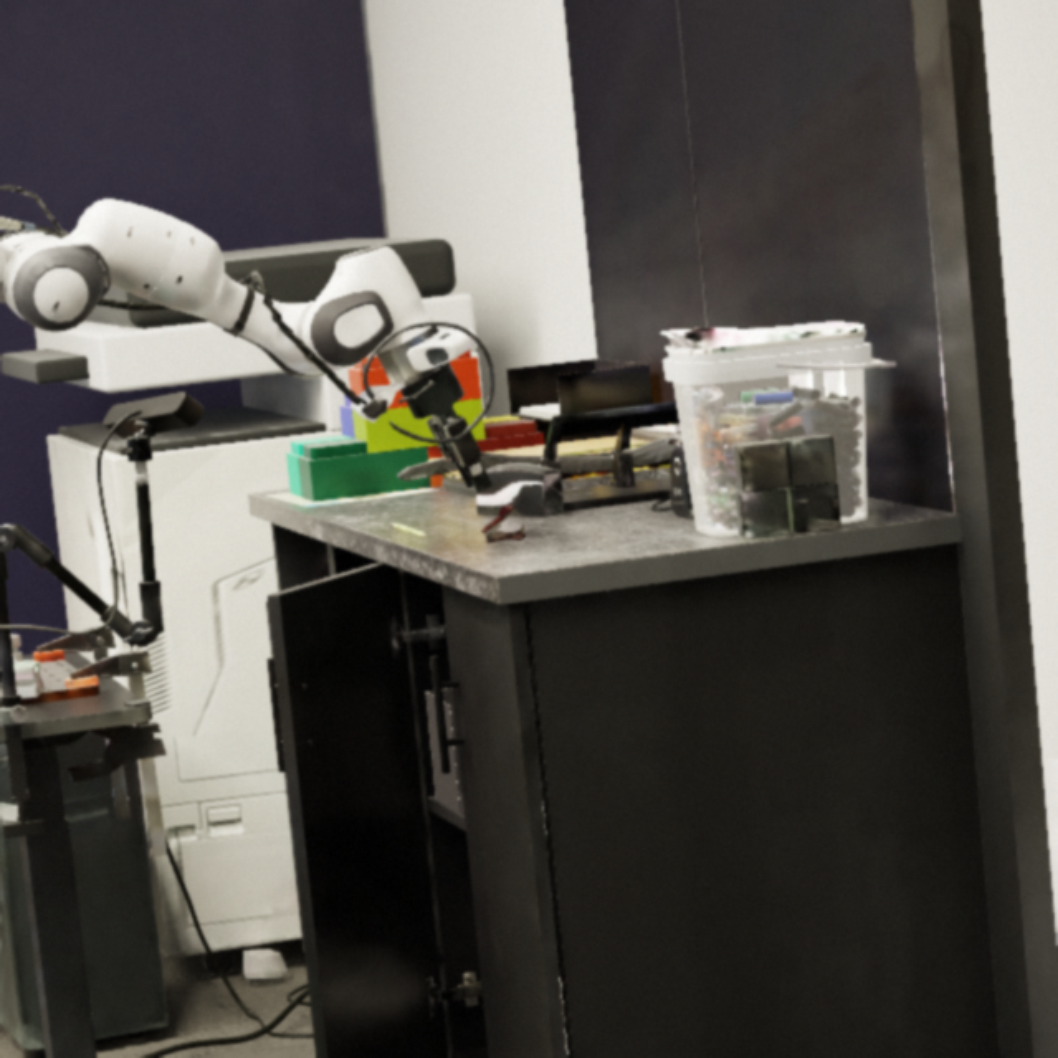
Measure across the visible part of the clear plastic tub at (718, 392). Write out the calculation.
True size ≈ 23.9 cm
Edges: (681, 434), (865, 425)
Apparent size = sqrt((865 - 681)^2 + (434 - 425)^2) = 184 px
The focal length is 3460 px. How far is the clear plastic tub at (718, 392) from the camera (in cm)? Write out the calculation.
Distance from the camera = focal length * true size / apparent size = 3460 * 23.9 / 184 = 449.4 cm
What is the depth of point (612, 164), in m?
5.593
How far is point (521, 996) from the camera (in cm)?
443.1
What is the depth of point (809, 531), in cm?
437.5
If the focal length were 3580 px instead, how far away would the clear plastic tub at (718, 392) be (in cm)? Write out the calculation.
Distance from the camera = focal length * true size / apparent size = 3580 * 23.9 / 184 = 465.0 cm
